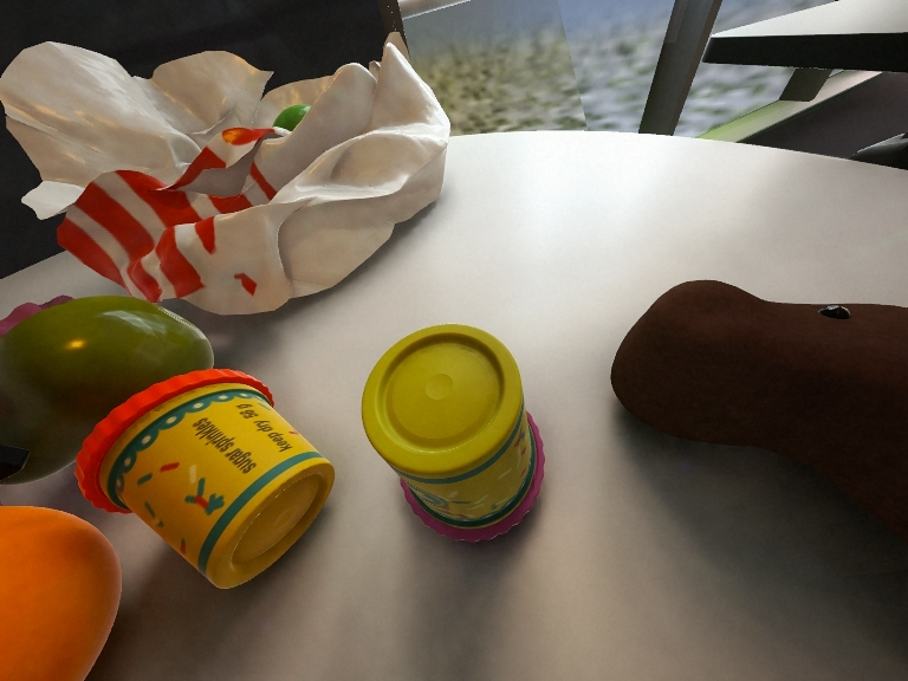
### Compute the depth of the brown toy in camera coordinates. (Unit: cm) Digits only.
5.7

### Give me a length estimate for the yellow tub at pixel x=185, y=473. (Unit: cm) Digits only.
6.1

